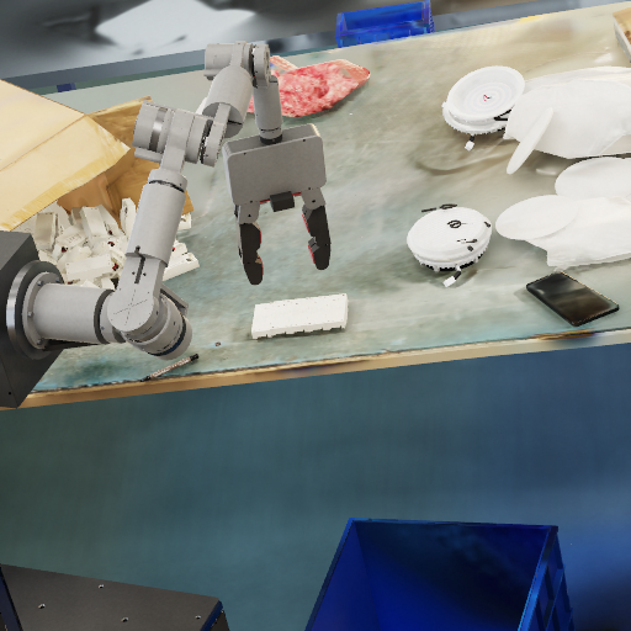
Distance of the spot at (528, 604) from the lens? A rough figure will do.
roughly 446cm
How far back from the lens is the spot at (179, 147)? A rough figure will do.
roughly 391cm
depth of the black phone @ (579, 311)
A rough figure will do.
roughly 448cm
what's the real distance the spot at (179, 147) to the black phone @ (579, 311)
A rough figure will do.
roughly 96cm
